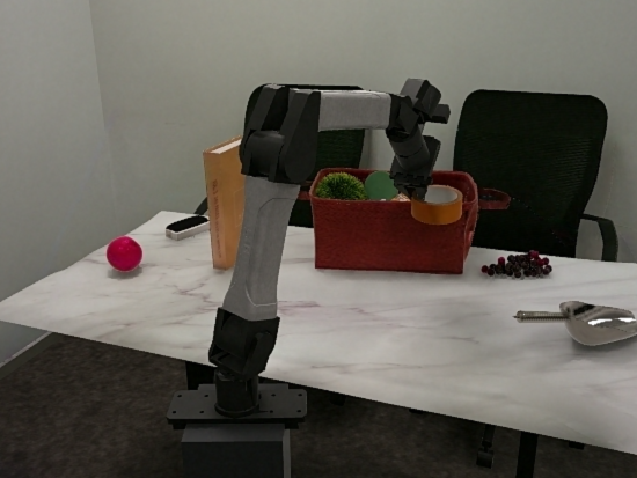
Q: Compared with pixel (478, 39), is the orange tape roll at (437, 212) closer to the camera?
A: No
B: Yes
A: B
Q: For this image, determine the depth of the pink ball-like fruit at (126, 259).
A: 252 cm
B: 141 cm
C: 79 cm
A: B
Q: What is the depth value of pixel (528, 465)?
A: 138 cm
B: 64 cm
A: A
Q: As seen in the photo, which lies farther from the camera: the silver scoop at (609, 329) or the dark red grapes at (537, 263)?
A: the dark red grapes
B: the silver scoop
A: A
